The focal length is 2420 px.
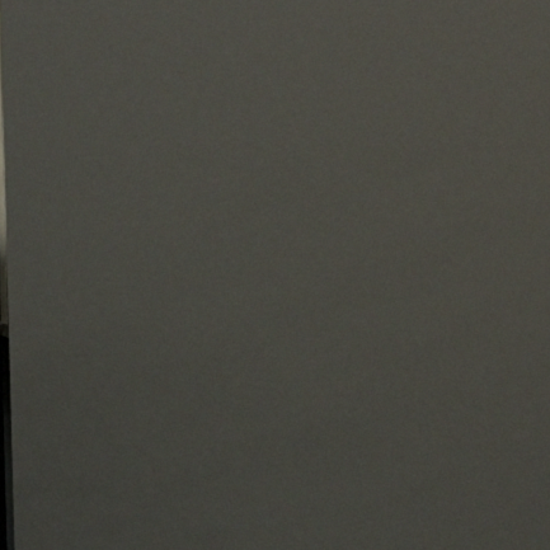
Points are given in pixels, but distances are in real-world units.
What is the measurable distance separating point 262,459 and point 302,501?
0.209 m

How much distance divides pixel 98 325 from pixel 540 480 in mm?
1297

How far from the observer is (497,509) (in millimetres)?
5386

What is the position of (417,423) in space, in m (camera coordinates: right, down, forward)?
(0.338, 0.353, 5.744)

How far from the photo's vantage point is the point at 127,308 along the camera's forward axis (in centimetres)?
627.9

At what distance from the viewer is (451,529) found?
5.306 meters

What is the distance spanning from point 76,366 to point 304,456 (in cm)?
70.5

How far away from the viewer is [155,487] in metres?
5.440

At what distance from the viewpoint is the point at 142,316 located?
20.452 ft

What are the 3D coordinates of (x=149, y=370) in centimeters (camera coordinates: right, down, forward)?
(-31.0, 23.5, 596.2)

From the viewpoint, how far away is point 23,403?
5.788 meters

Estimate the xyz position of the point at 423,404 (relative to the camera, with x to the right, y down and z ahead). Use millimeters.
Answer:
(359, 313, 5833)

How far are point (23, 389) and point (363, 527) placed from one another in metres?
1.015

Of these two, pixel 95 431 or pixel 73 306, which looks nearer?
pixel 95 431

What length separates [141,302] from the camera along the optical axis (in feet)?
20.700

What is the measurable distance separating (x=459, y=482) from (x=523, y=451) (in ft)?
0.722

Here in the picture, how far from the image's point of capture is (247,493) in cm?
542.5

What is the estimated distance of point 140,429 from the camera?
5.682 meters

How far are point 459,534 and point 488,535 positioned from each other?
0.209ft
